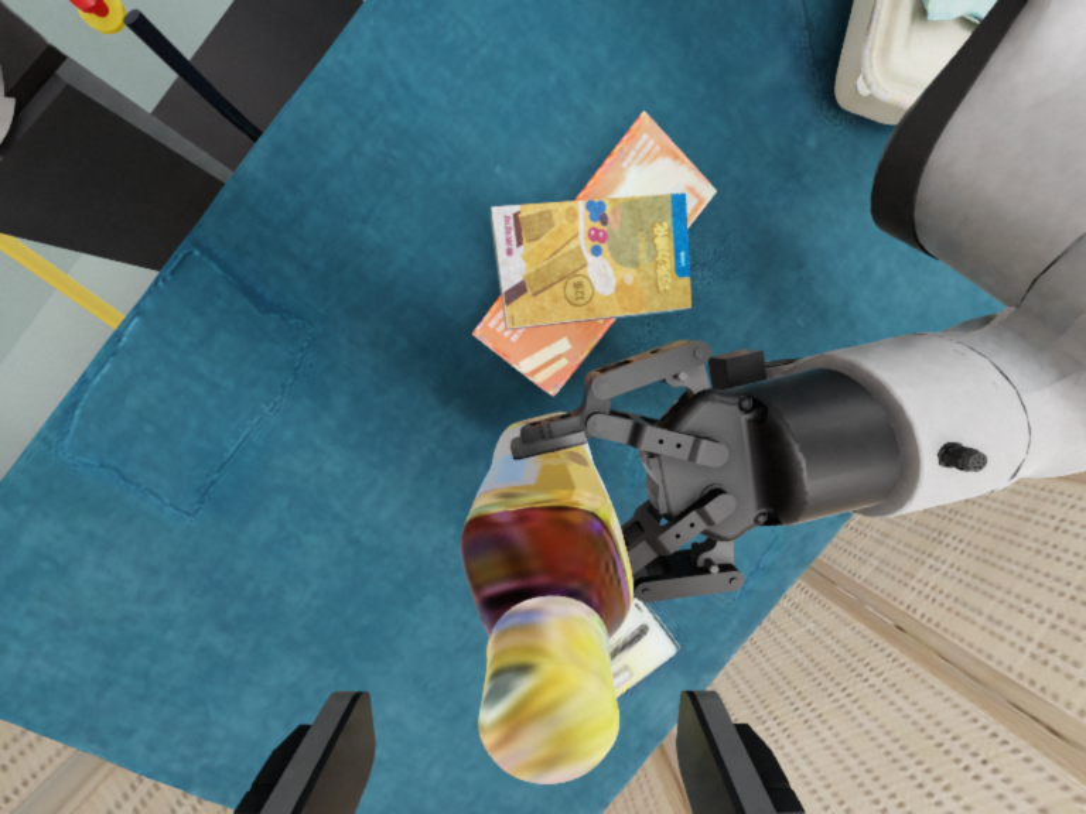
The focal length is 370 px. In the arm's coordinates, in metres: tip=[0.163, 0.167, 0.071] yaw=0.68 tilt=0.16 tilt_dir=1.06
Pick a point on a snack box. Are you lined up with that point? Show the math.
Snack box: at (597, 238)
Spot straight below the gripper: (518, 650)
Gap right in the picture ~ 0.078 m
Gap up in the picture ~ 0.168 m
Picture right, in the arm's axes = (cos(yaw), sin(yaw)) = (cos(0.68), sin(0.68)) = (0.778, 0.629)
Picture up, in the arm's axes = (-sin(yaw), cos(yaw)) = (-0.629, 0.778)
Move = gap right * picture right + gap up * picture up = 0.078 * (0.778, 0.629) + 0.168 * (-0.629, 0.778) = (-0.045, 0.180) m
Target = tip + move = (0.163, 0.167) + (-0.045, 0.180) = (0.118, 0.347) m
Distance to move = sqrt((-0.045)**2 + 0.180**2) = 0.186 m
Lined up (within 0.02 m)? 0.186 >= 0.02, so no
